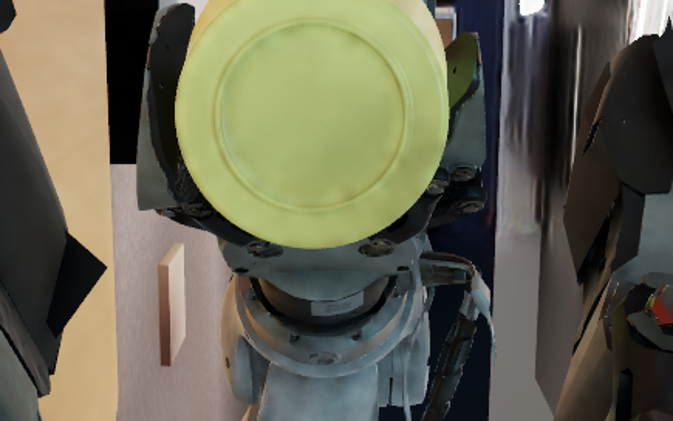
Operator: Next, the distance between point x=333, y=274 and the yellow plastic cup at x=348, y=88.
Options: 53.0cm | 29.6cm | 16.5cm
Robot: 16.5cm
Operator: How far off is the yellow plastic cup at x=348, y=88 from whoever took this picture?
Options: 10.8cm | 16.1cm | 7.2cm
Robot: 16.1cm
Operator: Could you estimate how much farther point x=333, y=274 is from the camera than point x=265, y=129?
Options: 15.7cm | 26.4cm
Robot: 15.7cm
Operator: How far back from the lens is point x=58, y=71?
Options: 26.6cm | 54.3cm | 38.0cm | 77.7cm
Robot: 77.7cm
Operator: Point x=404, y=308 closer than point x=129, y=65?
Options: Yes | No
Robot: Yes
